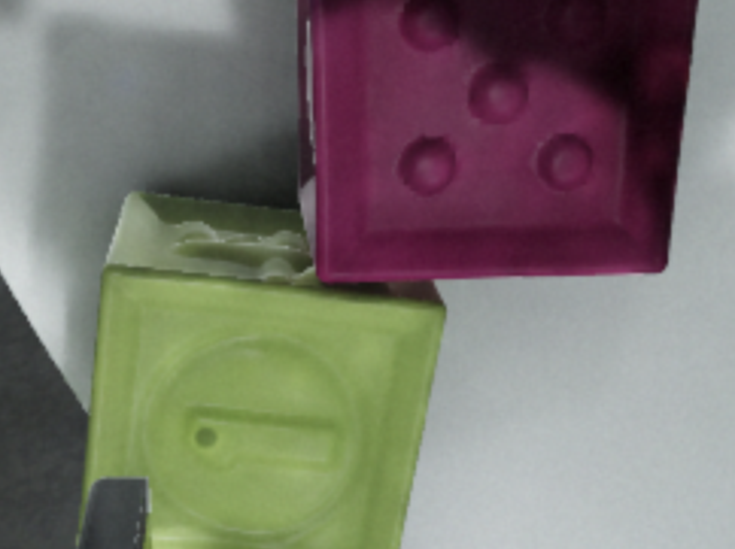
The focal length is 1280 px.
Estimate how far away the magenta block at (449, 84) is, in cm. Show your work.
Real span ≈ 6.0 cm
Edges: (297, 84), (689, 84)
Apparent span = 689 - 297 = 392 px
Distance = focal length * real span / apparent span = 1280 * 6.0 / 392 = 19.6 cm
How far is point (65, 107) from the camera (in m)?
0.236
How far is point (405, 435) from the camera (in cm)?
20.2
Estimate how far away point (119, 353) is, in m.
0.199
